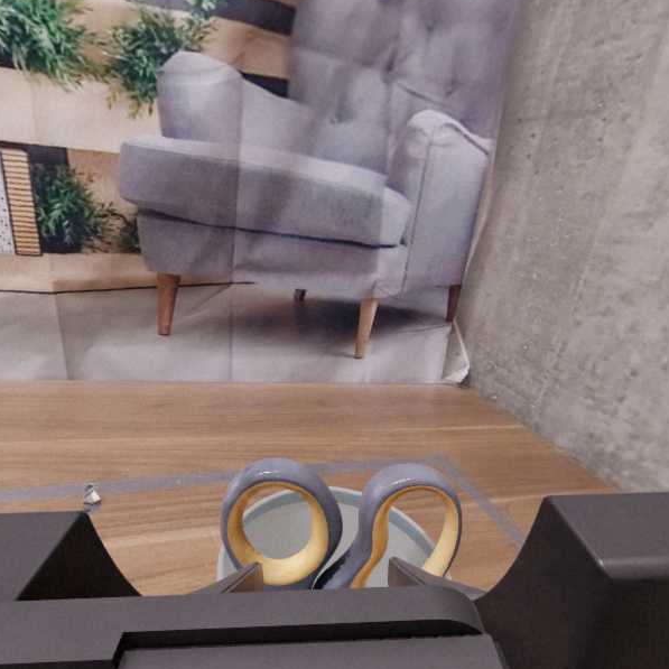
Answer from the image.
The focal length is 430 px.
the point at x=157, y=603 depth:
3.5 centimetres
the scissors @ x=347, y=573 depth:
16.1 centimetres
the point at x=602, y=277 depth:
64.5 centimetres
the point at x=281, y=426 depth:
61.0 centimetres
